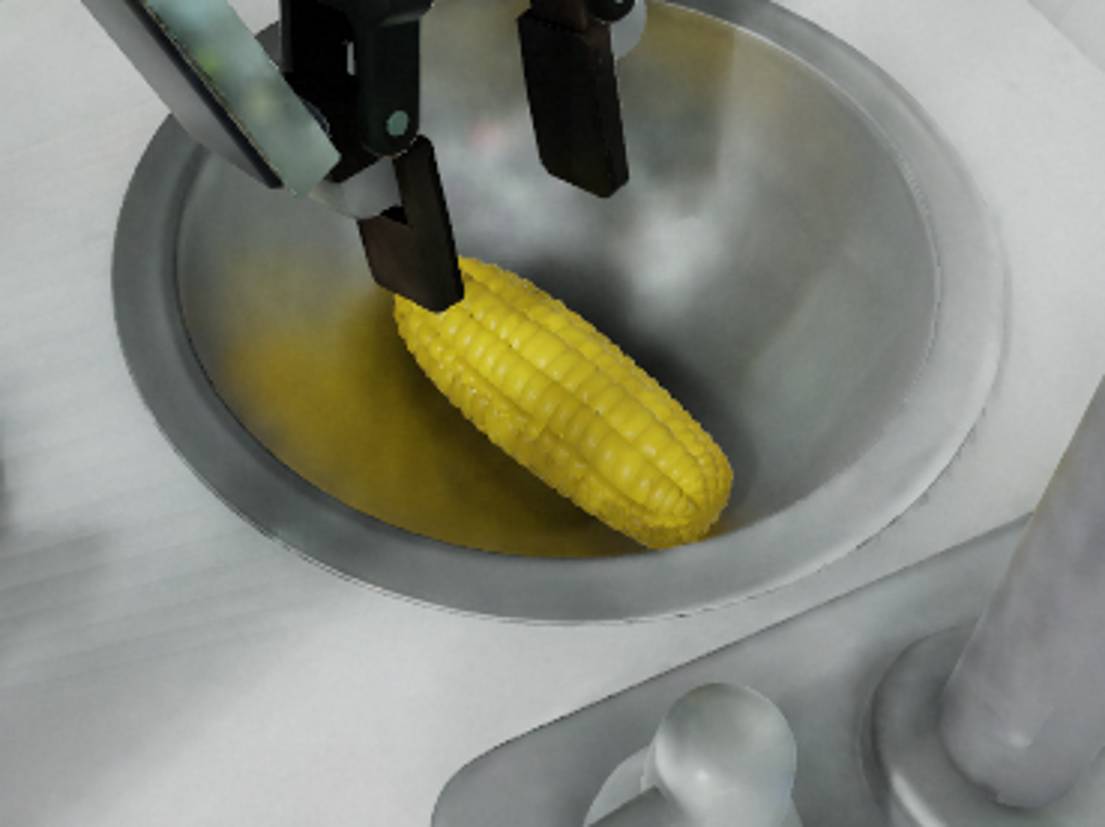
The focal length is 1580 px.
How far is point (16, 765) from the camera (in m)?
0.228
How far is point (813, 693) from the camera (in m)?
0.220
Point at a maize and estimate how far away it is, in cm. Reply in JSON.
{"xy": [531, 391], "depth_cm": 31.8}
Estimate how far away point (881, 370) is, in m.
0.307
